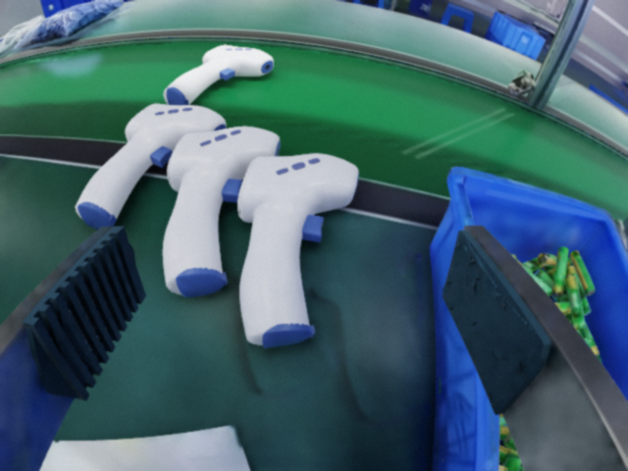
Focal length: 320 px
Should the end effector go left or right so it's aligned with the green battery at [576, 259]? right
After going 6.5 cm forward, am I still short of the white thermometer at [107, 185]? yes
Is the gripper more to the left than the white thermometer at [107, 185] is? no
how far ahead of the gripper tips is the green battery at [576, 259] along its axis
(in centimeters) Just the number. 10.7
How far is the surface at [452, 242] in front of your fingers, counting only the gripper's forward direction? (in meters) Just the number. 0.098
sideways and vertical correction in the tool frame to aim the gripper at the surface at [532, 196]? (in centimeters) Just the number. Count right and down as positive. [16.3, 1.9]
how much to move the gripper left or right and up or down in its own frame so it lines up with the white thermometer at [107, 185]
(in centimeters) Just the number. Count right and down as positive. [-15.6, 2.1]
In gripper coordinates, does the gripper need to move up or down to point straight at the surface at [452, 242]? down
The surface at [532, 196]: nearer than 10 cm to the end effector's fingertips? no
